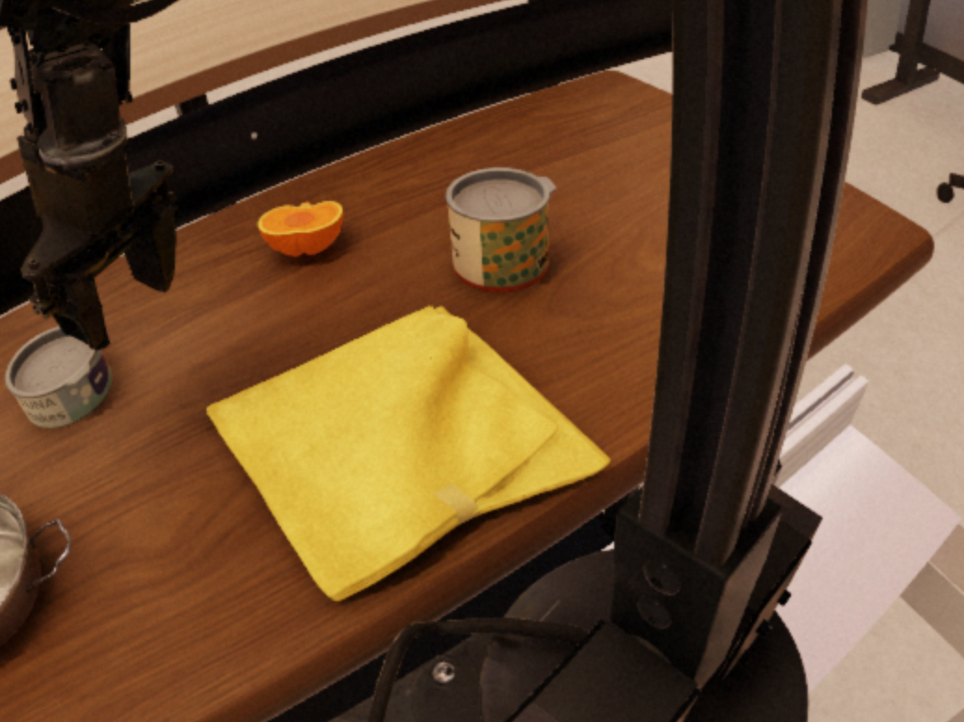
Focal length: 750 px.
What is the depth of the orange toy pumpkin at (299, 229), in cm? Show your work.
Actual span ≈ 5.7 cm
Edge pixels: (260, 234), (342, 225)
Apparent span = sqrt((342 - 260)^2 + (234 - 225)^2) = 82 px
Depth = focal length * actual span / apparent span = 750 * 5.7 / 82 = 52.1 cm
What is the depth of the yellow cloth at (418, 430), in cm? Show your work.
Actual span ≈ 15.4 cm
Edge pixels: (268, 506), (524, 378)
Apparent span = sqrt((524 - 268)^2 + (506 - 378)^2) = 286 px
Depth = focal length * actual span / apparent span = 750 * 15.4 / 286 = 40.4 cm
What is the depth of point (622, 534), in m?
0.14
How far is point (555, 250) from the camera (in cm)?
49.0
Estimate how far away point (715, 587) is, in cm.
13.0
